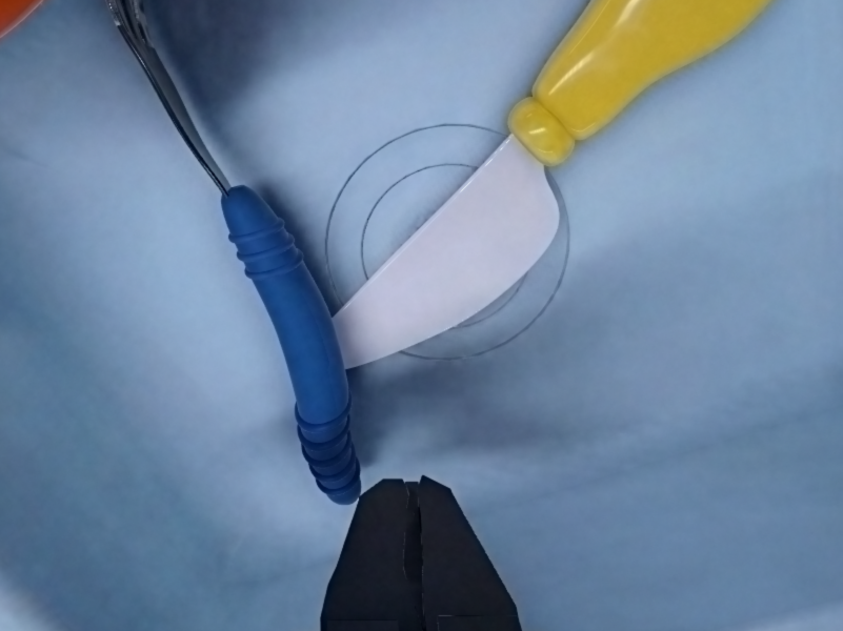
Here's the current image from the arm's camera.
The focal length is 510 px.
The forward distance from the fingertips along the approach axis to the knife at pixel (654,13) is 0.8 inches.
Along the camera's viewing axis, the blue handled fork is 4.1 inches out.
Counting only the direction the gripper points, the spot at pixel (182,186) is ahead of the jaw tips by 1.4 inches.
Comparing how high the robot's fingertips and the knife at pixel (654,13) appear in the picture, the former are lower.
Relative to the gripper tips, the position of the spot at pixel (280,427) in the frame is higher.
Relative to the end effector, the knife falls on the right.
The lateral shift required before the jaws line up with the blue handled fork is 1.2 inches left.
